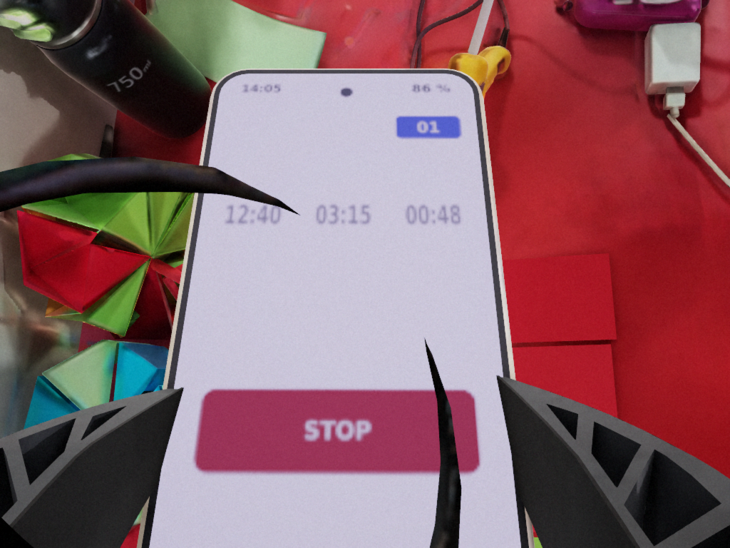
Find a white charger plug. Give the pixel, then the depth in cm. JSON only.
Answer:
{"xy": [677, 51], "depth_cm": 52.3}

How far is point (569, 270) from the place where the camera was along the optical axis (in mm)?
534

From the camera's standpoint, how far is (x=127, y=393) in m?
0.504

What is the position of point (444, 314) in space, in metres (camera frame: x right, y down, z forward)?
(0.019, 0.009, 0.144)

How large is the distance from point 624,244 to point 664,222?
0.124ft

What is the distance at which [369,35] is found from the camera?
0.614 metres

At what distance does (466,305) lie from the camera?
14.5cm

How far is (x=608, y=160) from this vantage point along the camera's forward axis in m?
0.544

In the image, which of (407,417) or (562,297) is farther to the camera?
(562,297)

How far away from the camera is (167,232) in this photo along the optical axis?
539 millimetres

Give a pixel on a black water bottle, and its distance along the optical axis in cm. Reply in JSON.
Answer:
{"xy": [170, 93], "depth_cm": 56.3}

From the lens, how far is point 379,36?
611 millimetres

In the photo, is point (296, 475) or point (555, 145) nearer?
point (296, 475)

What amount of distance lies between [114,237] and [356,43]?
1.009 feet

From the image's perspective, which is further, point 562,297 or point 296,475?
point 562,297

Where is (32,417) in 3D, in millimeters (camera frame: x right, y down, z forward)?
(-282, 121, 520)

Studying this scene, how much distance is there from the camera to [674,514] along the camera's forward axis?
9.8 centimetres

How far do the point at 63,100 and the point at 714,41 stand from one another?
23.38 inches

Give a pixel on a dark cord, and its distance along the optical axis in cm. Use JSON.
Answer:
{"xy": [418, 51], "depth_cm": 59.0}

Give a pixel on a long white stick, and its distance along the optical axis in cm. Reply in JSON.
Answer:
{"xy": [487, 8], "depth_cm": 47.7}

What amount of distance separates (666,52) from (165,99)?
0.445m
